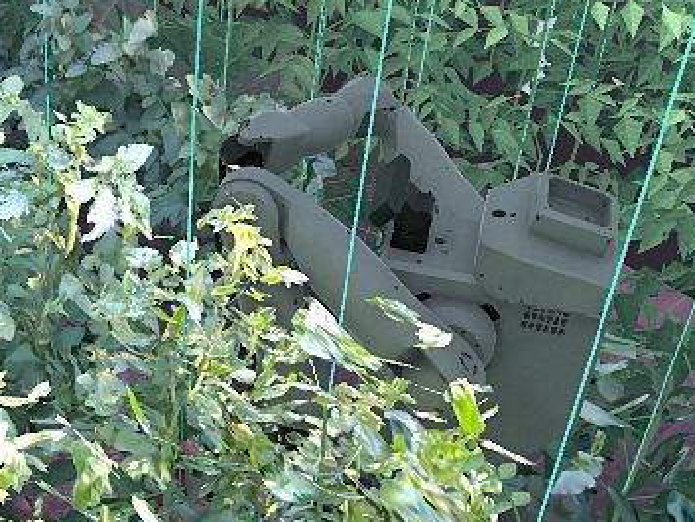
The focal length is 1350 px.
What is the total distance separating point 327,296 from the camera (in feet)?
7.122

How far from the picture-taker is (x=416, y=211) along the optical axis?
7.534ft

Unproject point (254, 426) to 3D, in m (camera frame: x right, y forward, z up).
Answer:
(-0.162, 2.367, -0.291)

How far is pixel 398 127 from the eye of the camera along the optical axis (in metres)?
2.769

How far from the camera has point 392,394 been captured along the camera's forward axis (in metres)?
1.971

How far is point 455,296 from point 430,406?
0.206 meters

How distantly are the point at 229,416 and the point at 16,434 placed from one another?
36.4 cm

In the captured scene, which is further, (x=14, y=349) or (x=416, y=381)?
(x=14, y=349)

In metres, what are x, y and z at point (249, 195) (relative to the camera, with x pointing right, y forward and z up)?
(-0.155, 2.129, 0.102)

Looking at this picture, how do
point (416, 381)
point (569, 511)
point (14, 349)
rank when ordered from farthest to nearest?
point (569, 511), point (14, 349), point (416, 381)

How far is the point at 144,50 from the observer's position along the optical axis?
3.835m

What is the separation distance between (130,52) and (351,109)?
0.835m

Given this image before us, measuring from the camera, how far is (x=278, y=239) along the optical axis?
7.098ft

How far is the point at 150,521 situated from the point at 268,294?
52.4 centimetres

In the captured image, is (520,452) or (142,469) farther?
(520,452)

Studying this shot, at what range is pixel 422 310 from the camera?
86.81 inches

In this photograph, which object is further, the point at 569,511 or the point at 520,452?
the point at 569,511

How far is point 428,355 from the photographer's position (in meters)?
2.175

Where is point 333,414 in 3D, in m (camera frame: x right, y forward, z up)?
(-0.022, 2.140, -0.243)

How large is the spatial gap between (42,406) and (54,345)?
0.666ft

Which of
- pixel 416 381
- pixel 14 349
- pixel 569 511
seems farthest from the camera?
pixel 569 511

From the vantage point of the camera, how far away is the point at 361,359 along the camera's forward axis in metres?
1.914

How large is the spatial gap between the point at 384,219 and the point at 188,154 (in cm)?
115.5
